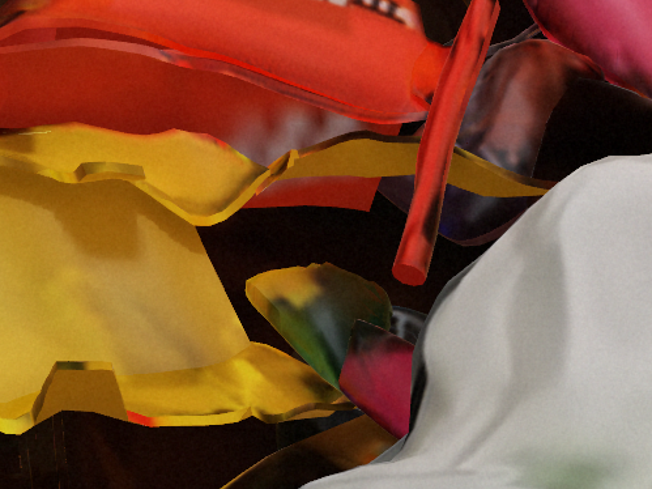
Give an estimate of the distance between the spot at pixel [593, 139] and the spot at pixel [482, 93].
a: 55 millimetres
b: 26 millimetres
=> b
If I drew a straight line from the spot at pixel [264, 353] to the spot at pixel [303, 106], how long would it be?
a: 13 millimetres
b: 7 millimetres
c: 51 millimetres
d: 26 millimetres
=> c
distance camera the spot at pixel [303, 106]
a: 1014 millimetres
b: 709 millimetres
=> a
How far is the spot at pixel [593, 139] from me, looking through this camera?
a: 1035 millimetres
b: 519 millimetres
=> a
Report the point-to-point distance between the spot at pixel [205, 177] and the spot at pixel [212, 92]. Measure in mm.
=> 19 millimetres
